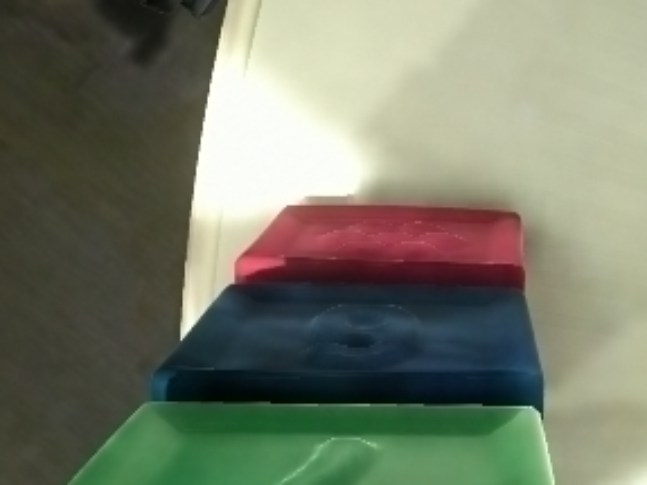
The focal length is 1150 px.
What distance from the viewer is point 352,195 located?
26.8 centimetres

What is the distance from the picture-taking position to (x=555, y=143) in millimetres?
262

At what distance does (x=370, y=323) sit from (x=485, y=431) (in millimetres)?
53

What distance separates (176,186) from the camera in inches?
53.61

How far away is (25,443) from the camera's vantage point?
1.43 meters

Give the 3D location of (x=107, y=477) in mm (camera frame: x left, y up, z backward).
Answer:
(24, -26, -129)

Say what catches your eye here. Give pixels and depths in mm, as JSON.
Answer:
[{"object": "pink block", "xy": [447, 251], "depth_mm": 233}]

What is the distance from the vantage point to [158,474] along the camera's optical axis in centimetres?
13.3

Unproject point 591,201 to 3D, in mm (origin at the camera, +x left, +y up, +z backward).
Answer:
(-62, 9, -263)

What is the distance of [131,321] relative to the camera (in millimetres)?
1393

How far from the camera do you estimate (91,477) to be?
12.7 centimetres

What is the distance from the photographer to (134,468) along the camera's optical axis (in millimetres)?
134
